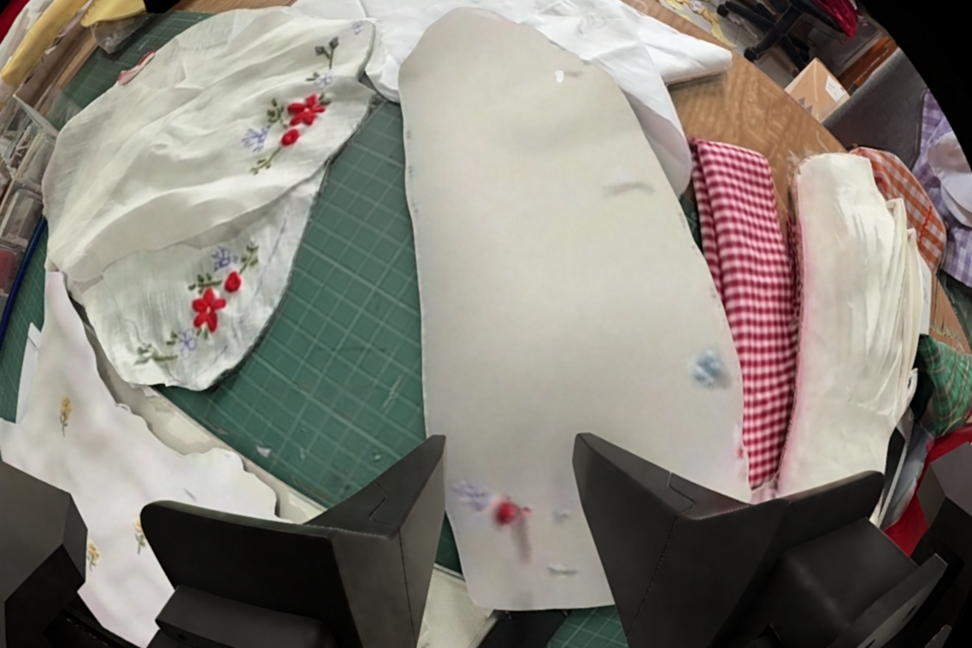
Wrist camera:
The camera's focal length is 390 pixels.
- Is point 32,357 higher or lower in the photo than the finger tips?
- higher
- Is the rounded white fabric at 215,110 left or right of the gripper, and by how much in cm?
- left: 15cm
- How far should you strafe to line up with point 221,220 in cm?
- left: 12cm
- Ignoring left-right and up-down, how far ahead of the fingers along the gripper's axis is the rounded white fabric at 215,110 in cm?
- 8cm
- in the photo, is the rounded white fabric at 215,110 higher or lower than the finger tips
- higher
